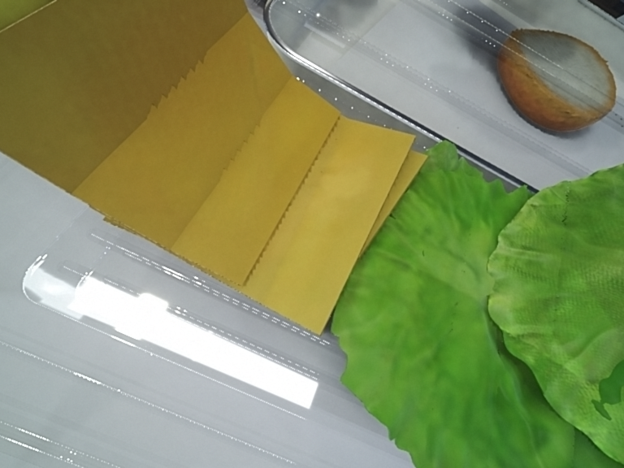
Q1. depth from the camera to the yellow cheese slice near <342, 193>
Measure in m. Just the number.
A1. 0.091

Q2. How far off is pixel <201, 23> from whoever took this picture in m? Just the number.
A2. 0.076

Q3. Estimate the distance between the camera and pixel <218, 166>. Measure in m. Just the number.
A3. 0.082

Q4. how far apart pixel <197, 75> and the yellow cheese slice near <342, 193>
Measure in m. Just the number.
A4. 0.056

